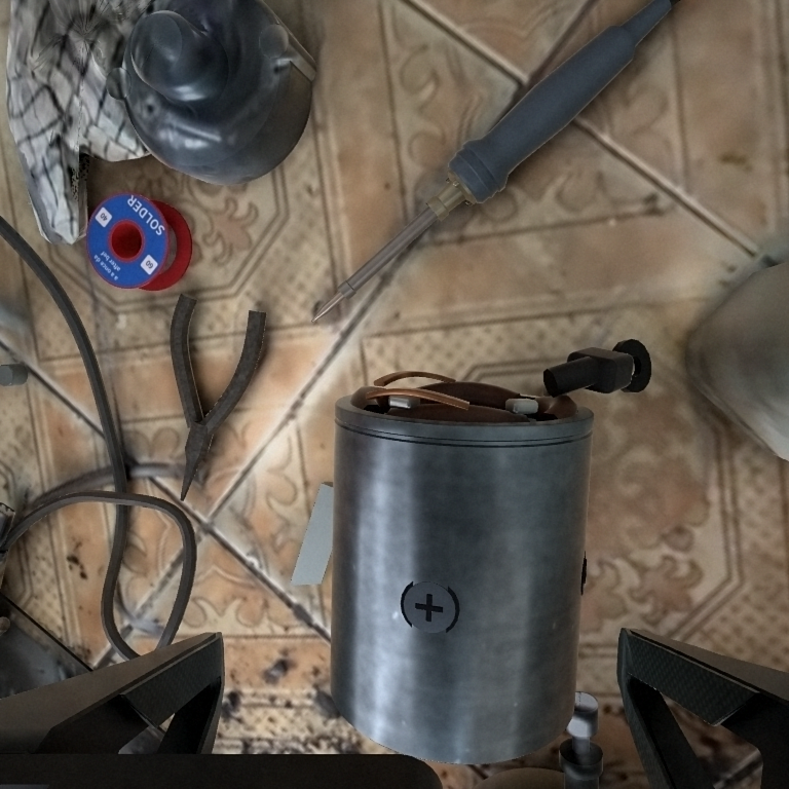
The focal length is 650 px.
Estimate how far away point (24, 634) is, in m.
0.429
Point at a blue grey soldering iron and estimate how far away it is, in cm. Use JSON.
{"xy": [578, 72], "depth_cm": 29.7}
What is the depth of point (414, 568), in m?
0.183
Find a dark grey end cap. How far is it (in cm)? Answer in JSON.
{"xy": [202, 67], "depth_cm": 30.1}
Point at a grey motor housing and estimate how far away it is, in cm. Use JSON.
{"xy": [430, 602], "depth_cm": 18.2}
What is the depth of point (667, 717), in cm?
14.4
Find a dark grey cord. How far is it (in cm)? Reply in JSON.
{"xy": [65, 307], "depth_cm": 35.3}
